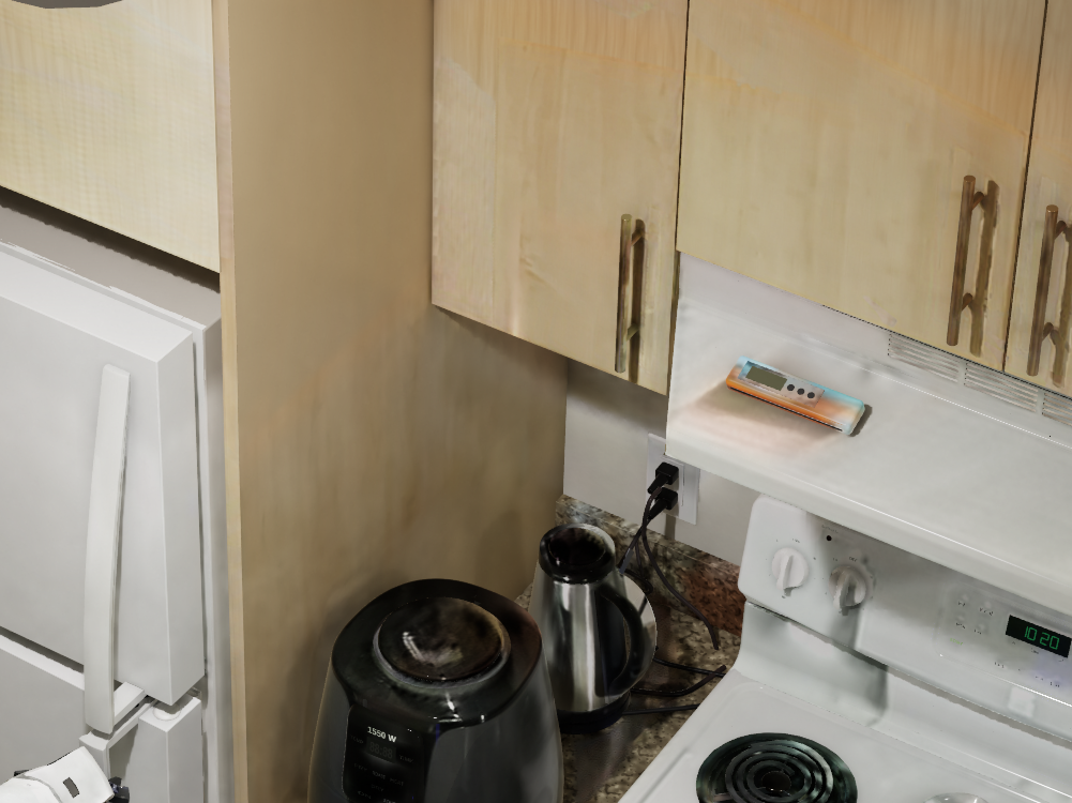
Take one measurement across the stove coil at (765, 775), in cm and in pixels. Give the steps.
True size ≈ 12.5 cm
Endpoints: (727, 767), (831, 790)
Apparent size = sqrt((831 - 727)^2 + (790 - 767)^2) = 107 px
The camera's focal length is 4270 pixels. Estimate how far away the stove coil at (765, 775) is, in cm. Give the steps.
Distance from the camera = focal length * true size / apparent size = 4270 * 12.5 / 107 = 498.8 cm
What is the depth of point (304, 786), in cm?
497.8
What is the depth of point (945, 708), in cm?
502.7
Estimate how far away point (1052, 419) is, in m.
4.393
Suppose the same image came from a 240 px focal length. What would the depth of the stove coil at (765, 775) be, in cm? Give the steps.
Distance from the camera = focal length * true size / apparent size = 240 * 12.5 / 107 = 28.0 cm
